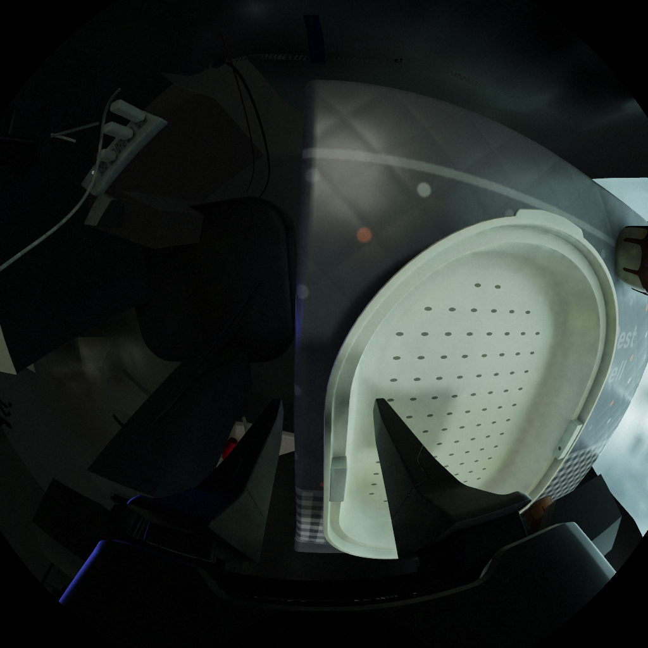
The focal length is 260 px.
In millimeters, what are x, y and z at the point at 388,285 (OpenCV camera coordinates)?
(24, -15, 98)

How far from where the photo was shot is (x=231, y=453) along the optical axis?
0.271ft

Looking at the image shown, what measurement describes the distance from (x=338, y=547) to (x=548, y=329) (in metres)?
0.25

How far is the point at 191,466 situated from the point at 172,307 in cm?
48.8

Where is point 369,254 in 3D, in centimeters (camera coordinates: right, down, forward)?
(2.6, -3.9, 14.4)

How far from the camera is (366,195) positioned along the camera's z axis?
0.437ft

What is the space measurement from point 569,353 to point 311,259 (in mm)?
213

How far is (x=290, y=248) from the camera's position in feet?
2.15

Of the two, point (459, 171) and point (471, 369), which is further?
point (471, 369)

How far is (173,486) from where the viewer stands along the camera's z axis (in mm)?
296

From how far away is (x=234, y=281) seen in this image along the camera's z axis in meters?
0.66

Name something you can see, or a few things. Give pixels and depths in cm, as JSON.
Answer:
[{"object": "power strip", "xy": [124, 137], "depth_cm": 31.1}, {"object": "small box", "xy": [105, 204], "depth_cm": 37.3}]

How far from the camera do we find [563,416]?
0.15m

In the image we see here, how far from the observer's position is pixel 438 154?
0.12 metres

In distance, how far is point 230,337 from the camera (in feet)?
2.35

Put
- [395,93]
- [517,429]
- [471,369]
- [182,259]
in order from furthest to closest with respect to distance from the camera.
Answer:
[182,259] > [517,429] > [471,369] > [395,93]

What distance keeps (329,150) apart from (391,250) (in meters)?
0.07
